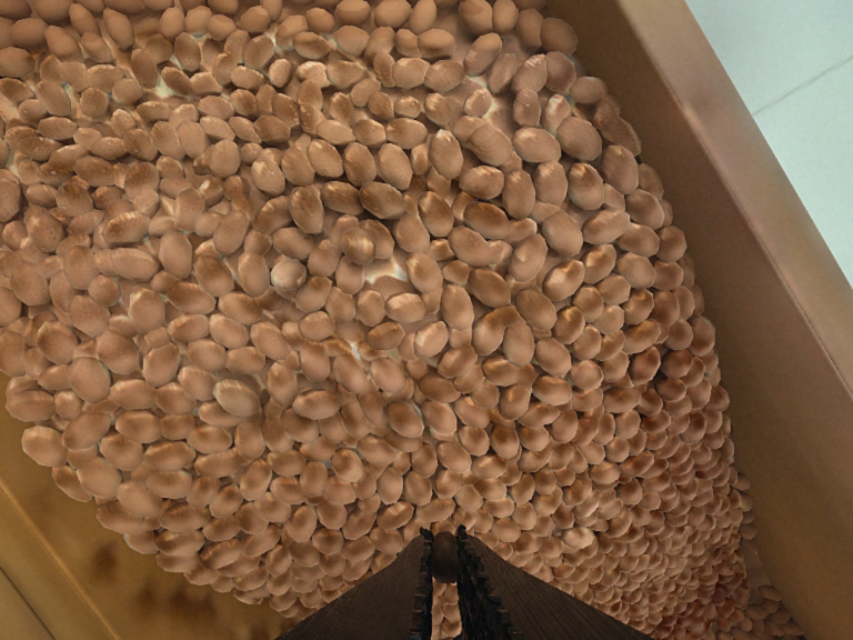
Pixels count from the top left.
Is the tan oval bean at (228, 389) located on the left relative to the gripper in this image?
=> Yes
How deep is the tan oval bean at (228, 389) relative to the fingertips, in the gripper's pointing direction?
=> About 0.025 metres
